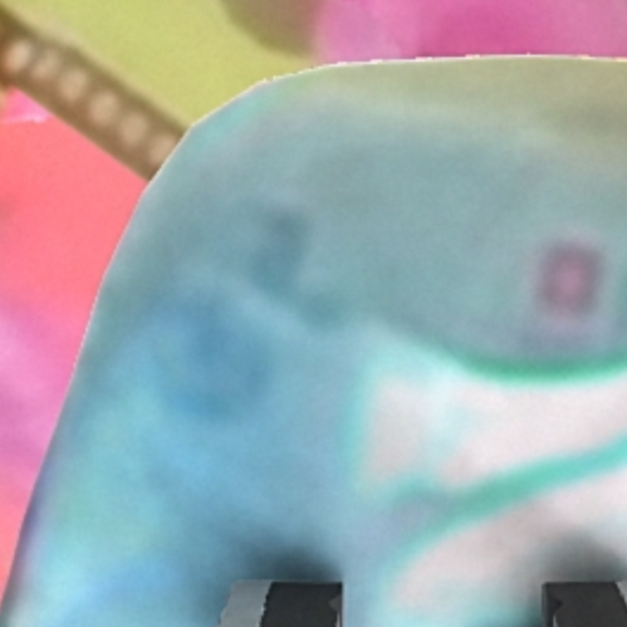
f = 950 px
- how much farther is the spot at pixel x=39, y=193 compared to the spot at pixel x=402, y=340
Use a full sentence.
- Behind the spot at pixel x=402, y=340, at a greater camera distance, sits the spot at pixel x=39, y=193, by 6.2 inches.
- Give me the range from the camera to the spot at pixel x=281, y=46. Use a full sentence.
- From where the picture was taken, the spot at pixel x=281, y=46 is about 10.4 inches away.
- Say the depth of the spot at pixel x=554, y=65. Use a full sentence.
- From the look of it, the spot at pixel x=554, y=65 is 4.9 inches from the camera.
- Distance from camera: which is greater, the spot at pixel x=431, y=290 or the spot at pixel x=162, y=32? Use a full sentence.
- Checking the spot at pixel x=431, y=290 against the spot at pixel x=162, y=32, the farther from the camera turns out to be the spot at pixel x=162, y=32.
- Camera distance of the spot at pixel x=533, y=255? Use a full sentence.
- In camera coordinates, the spot at pixel x=533, y=255 has a depth of 4.8 inches.
